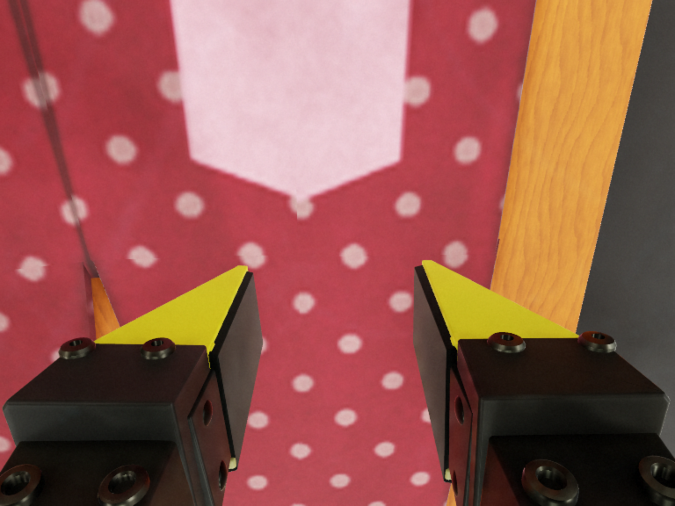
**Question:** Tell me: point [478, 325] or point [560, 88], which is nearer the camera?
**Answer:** point [478, 325]

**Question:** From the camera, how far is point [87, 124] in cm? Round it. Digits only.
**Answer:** 14

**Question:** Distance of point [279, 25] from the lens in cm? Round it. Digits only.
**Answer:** 13

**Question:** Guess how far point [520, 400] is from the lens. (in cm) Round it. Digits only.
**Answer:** 5

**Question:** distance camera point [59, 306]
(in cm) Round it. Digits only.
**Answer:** 16

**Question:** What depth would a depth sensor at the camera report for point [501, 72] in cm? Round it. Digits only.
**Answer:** 14

